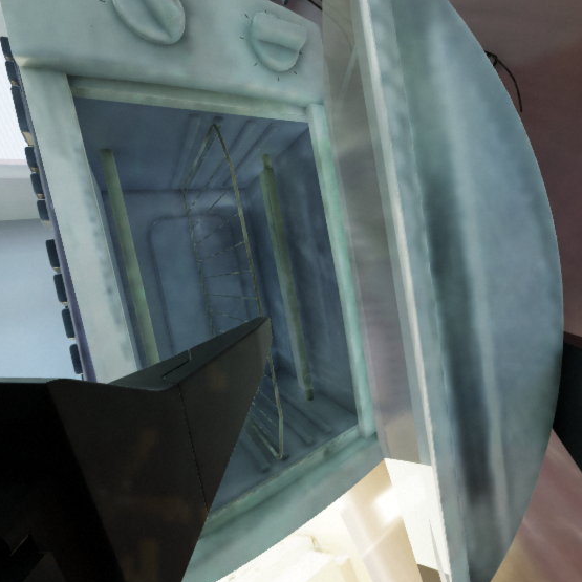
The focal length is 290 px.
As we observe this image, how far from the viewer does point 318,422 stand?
0.926 ft

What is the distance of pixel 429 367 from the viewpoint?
0.071 m

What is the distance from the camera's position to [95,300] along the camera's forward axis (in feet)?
0.561

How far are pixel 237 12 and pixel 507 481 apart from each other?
0.910ft

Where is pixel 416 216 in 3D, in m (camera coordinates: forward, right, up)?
(0.065, 0.031, 0.018)

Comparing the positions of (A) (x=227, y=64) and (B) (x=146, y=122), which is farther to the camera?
(B) (x=146, y=122)

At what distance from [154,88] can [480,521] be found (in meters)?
0.252

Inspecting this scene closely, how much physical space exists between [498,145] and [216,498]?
265mm

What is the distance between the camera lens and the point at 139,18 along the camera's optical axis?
15.9 centimetres

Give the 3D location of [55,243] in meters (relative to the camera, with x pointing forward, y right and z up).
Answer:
(0.215, -0.151, 0.033)

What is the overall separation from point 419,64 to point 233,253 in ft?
1.173

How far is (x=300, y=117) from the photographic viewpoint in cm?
22.5

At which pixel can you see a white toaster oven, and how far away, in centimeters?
[305, 201], 27.8 centimeters

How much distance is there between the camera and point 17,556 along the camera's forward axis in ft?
0.142

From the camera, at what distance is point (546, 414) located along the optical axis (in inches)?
2.78

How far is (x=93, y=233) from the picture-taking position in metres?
0.170

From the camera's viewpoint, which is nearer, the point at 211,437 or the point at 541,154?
the point at 211,437

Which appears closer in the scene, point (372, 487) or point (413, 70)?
point (413, 70)
